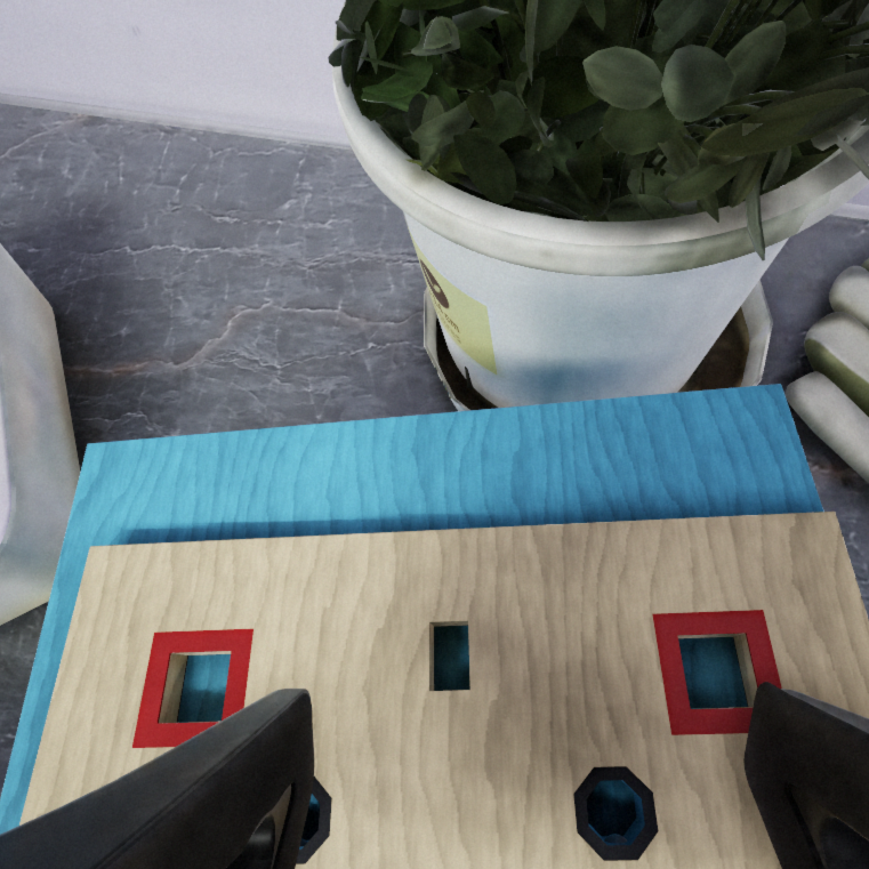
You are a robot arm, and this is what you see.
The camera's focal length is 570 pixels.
<question>From the camera, how far is the spot at (342, 402)? Give it in centimeters. Roughly is fine.</question>
<answer>About 29 cm</answer>
<question>How much approach distance remains between the fingertips and the spot at (670, 11)? Give it in centimeters. Roughly is fine.</question>
<answer>About 9 cm</answer>
<question>Before grasping the spot at (342, 402), what lateral and vertical alignment move is needed? Give it in centimeters. Roughly is fine.</question>
<answer>Left 7 cm and up 1 cm</answer>
<question>How far does the arm still need to advance before the fingertips are even with the spot at (161, 614)? Give it in centimeters. Roughly is fine.</question>
<answer>About 4 cm</answer>
<question>What's the sideways correction so the jaws line up with the spot at (670, 11)? Give it in centimeters. Roughly is fine.</question>
<answer>Right 4 cm</answer>
<question>State whether the spot at (161, 614) appears left or right of the gripper.</question>
<answer>Left</answer>
